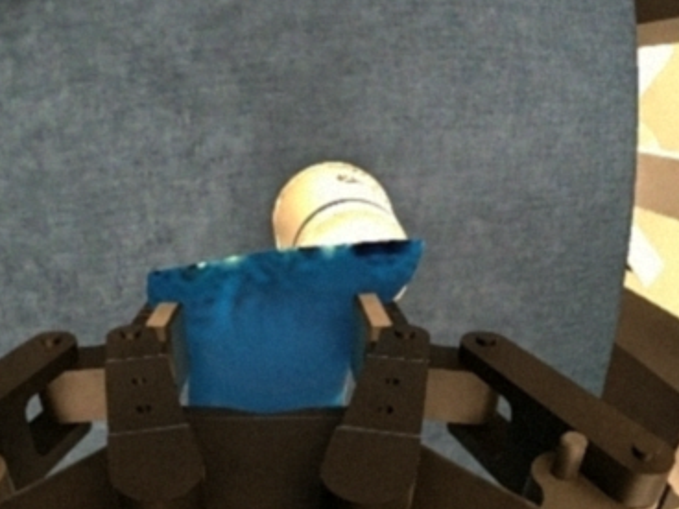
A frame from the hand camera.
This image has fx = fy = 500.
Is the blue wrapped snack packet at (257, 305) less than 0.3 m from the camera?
yes
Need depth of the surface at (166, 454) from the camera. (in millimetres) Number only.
59
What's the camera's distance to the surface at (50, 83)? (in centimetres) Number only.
26
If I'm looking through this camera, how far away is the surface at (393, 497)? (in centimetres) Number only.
5
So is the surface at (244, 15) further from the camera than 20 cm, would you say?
yes
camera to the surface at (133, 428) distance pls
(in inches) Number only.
3
